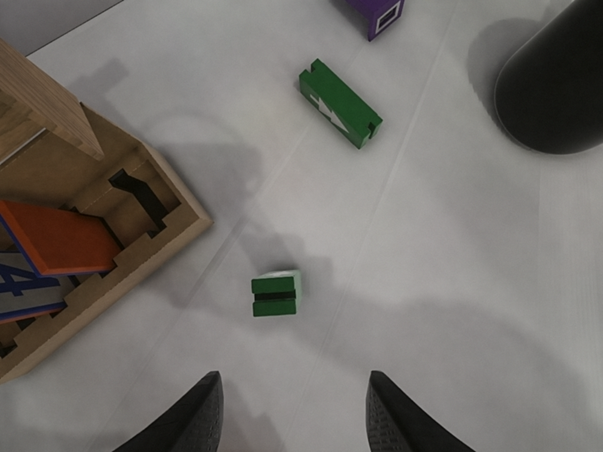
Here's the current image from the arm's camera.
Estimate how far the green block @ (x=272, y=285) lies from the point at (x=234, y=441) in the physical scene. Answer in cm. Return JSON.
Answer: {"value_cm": 14.7}
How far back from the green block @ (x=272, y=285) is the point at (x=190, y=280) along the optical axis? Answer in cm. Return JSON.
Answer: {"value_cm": 7.4}
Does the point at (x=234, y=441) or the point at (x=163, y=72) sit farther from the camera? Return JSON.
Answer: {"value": "point at (x=163, y=72)"}
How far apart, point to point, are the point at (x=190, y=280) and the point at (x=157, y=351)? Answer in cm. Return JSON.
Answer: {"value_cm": 6.0}
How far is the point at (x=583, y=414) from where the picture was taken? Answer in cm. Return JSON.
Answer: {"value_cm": 20.4}
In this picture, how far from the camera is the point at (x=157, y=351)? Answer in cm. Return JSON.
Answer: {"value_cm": 22.3}
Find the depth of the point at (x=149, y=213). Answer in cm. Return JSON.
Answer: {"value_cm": 22.6}
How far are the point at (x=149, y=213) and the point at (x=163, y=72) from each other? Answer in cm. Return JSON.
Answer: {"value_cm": 12.5}
